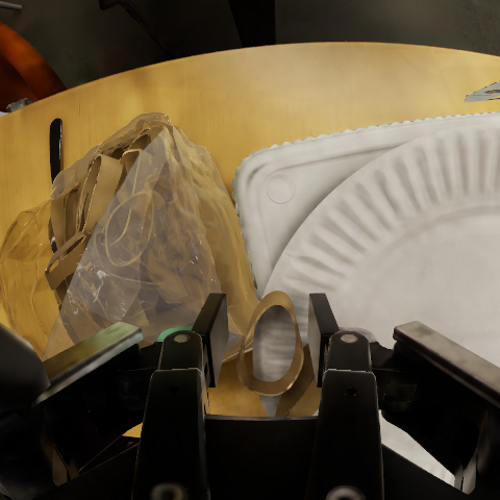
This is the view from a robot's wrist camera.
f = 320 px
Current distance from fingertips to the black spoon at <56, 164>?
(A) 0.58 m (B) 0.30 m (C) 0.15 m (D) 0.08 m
(B)
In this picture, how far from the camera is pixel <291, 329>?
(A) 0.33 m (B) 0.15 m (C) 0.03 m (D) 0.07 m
(B)
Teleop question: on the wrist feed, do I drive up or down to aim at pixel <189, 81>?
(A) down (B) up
(B)
